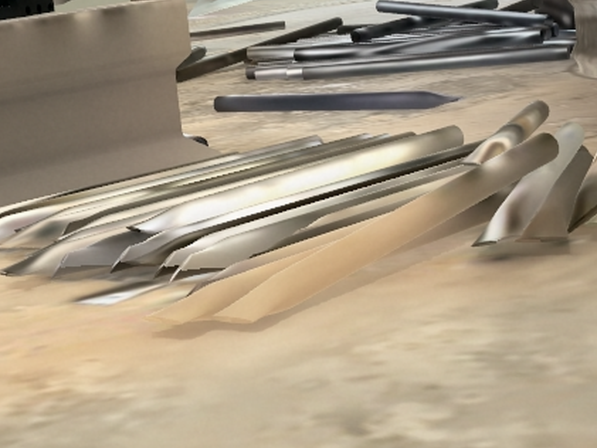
the point at (119, 265) compared to the point at (179, 23), nearer:
the point at (119, 265)
depth of the point at (197, 159):
29.6 inches
distant one of the point at (369, 41), the point at (573, 224):
the point at (369, 41)
the point at (573, 224) → the point at (119, 265) length:
6.3 inches
camera depth of the point at (162, 321):
17.4 inches
the point at (526, 233) distance from viewpoint:
19.7 inches
d(the point at (162, 321), the point at (197, 159)):
12.4 inches
